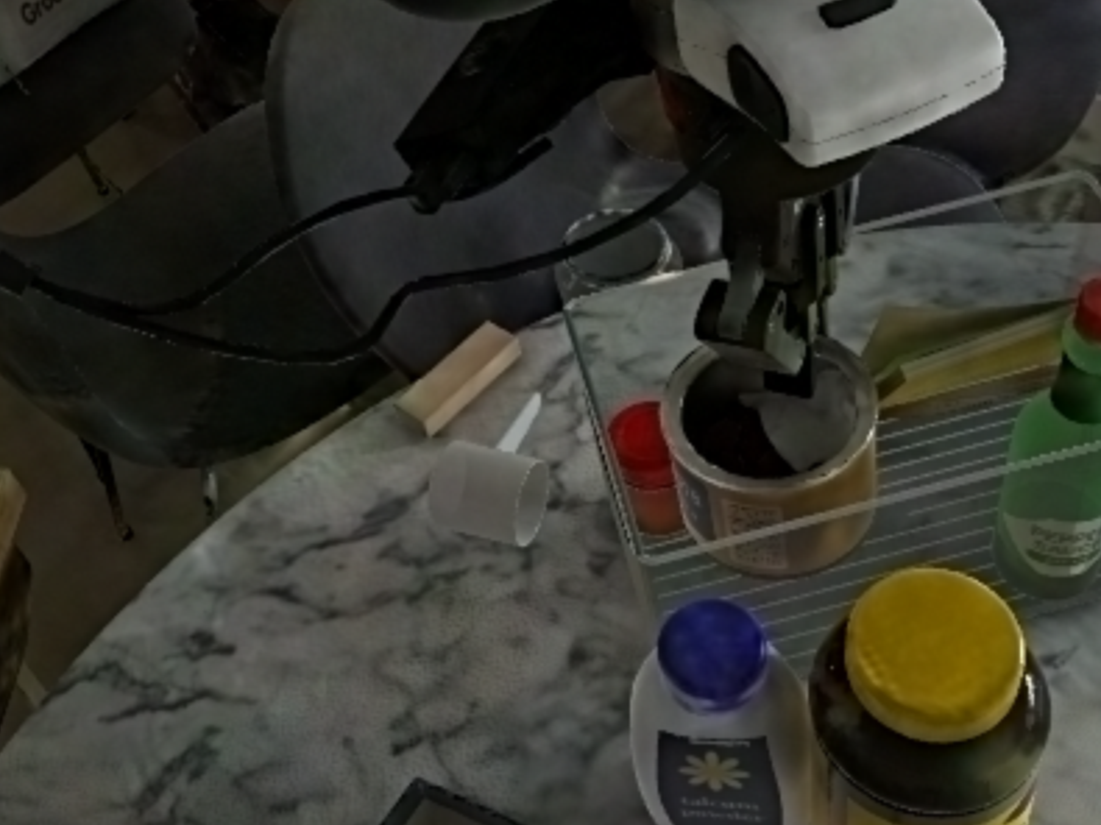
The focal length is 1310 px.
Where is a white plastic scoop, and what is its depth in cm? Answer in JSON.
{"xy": [461, 500], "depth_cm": 65.0}
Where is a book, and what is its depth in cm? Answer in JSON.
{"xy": [924, 355], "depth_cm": 51.8}
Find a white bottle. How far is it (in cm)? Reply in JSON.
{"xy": [726, 773], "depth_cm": 48.9}
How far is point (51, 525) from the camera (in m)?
1.712
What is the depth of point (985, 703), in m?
0.410
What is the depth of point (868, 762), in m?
0.434
